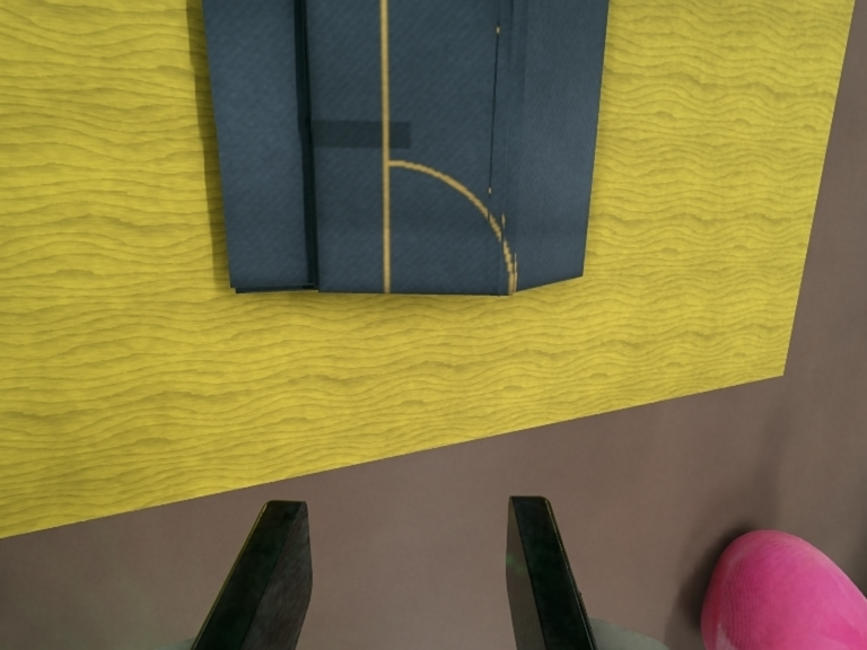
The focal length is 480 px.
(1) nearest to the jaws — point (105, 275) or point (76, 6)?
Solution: point (105, 275)
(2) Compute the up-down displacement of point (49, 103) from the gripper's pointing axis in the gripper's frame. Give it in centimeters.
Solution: 9.6 up
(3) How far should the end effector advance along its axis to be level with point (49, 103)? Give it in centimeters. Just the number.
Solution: 12.0
